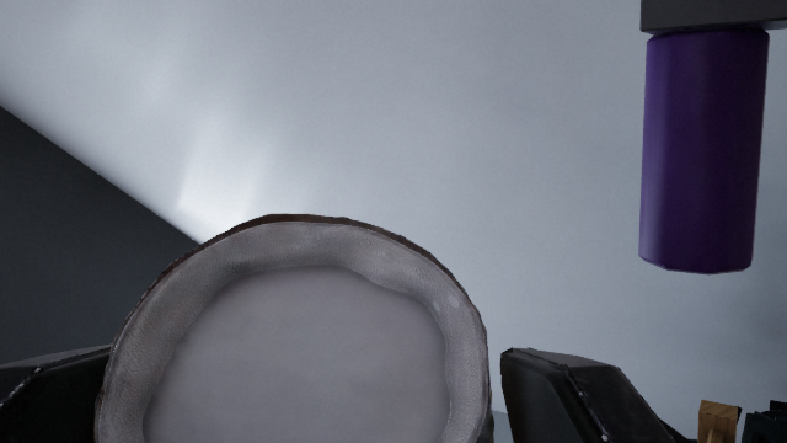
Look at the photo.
What's the overall length of the purple cylinder? In inches, please.

1.3

How far into the scene is the purple cylinder, counting from the camera? In inches, please.

3.4

